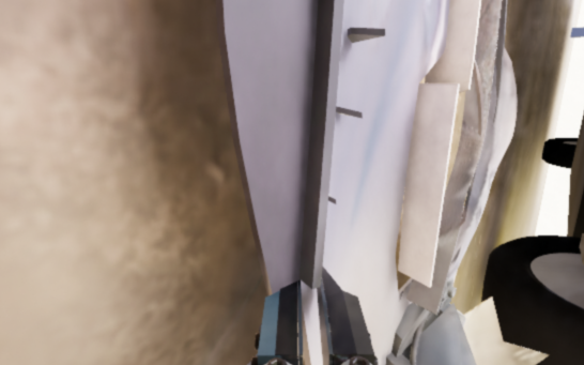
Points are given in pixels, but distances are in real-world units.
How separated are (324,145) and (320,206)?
0.021m

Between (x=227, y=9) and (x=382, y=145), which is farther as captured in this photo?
(x=382, y=145)

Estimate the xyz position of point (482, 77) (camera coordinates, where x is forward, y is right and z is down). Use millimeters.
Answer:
(337, 193, -106)

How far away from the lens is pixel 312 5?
0.109 metres

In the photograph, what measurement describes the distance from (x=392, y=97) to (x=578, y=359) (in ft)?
2.868

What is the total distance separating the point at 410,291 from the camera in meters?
0.316

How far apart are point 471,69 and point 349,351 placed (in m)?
0.218

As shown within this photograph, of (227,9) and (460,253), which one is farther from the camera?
(460,253)

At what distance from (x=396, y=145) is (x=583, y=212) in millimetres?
1406

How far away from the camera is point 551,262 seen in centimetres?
102.0

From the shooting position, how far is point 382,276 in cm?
27.6

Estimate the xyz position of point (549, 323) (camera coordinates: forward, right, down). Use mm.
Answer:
(772, 593, 325)

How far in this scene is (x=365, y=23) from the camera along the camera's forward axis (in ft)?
0.536

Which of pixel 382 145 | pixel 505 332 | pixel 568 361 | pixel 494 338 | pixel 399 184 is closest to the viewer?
pixel 382 145

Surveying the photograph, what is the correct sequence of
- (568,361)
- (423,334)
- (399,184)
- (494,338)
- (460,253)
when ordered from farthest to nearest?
(568,361), (494,338), (460,253), (423,334), (399,184)

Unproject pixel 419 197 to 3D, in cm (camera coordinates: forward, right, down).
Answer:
(26.3, 10.0, 1.2)

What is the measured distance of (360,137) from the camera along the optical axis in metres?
0.196

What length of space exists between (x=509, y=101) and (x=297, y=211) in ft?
1.086

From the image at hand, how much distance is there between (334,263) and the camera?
18.1 centimetres

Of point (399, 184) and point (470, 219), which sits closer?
point (399, 184)

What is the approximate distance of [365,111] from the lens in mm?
193

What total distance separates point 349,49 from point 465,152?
259 mm

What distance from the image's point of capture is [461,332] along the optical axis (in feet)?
1.086
